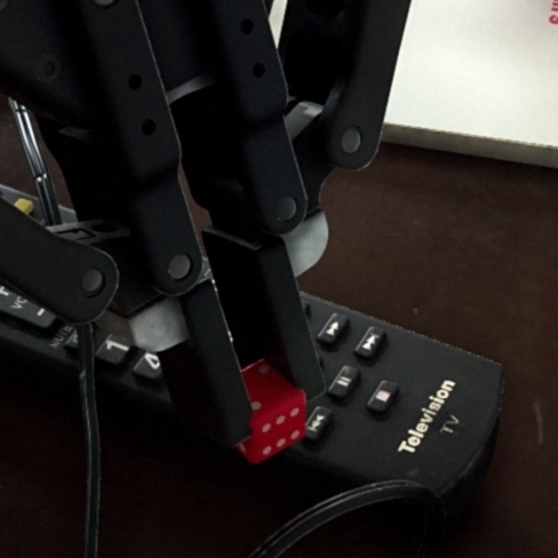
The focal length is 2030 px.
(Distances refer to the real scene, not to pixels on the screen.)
How far from point (x=463, y=276) is point (x=391, y=534)? Roughly is fine. Write numbers in words.
Answer: nine centimetres
How far from point (x=247, y=154) is point (x=273, y=273)? Roughly is fine. Write numbers in words.
Answer: three centimetres
How far from point (x=489, y=9) is point (x=255, y=20)? Roughly is fine. Write numbers in words.
Answer: twenty-four centimetres
Which object has the greater depth, point (x=114, y=34) or point (x=391, y=534)?
Answer: point (x=391, y=534)
What's nearer the camera in this picture, point (x=489, y=9) or point (x=247, y=154)?
Answer: point (x=247, y=154)
What's the depth of point (x=463, y=276) in this frame? Roughly is fine. Write numbers in words.
Answer: fifty-four centimetres
Estimate how far from the lens point (x=255, y=20) is. Roughly is fine. Write numbers in words.
Answer: thirty-eight centimetres
distance from camera to point (x=273, y=273)? Roughly is fine. Write numbers in words.
Answer: forty centimetres
